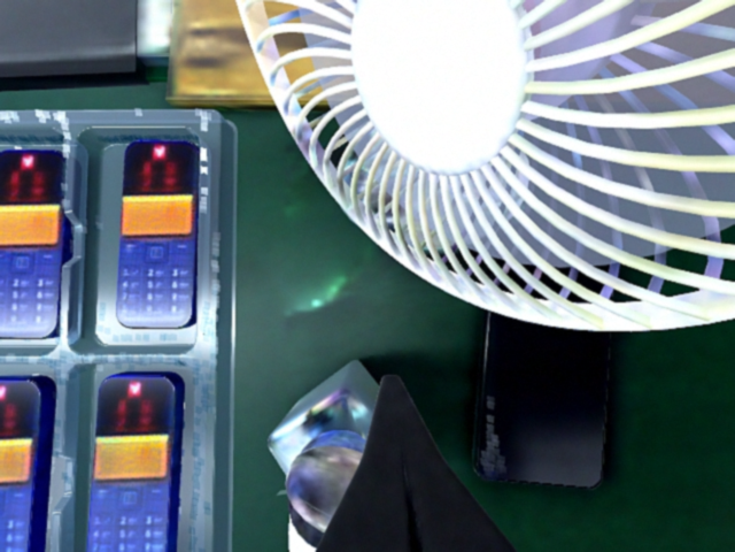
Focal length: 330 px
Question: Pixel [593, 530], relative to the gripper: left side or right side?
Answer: right

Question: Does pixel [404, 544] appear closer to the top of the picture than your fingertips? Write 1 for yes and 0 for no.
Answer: 0

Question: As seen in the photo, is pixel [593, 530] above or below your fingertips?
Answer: below

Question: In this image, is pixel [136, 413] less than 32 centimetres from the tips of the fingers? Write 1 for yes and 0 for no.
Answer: 1

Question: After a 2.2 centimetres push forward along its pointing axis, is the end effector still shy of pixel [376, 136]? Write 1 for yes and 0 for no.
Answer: 1

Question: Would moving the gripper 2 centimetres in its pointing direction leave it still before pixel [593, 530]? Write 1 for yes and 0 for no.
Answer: 1

